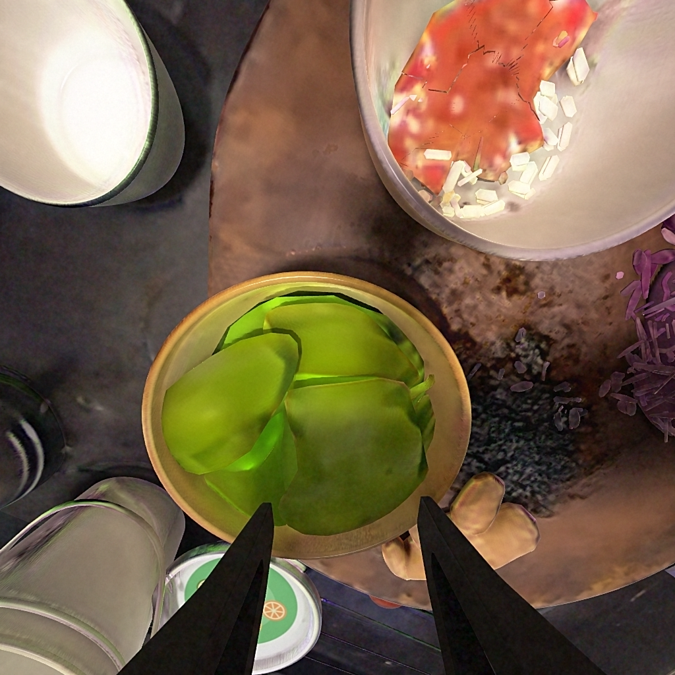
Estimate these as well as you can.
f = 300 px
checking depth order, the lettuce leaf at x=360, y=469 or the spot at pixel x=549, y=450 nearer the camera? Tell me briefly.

The lettuce leaf at x=360, y=469 is closest.

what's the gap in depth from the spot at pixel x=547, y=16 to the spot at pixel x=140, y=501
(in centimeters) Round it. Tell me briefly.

Around 15 centimeters deeper.

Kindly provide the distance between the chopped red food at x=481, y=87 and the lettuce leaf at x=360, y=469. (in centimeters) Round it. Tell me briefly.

~15 centimeters

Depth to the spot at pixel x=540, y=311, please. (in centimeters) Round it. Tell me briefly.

It's roughly 15 centimeters from the lens.

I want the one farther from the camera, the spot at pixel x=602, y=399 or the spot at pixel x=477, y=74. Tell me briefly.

My answer is the spot at pixel x=602, y=399.

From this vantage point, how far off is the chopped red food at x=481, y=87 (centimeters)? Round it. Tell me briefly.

Its depth is about 11 centimeters.

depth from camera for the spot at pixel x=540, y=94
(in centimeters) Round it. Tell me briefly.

It's about 11 centimeters away.

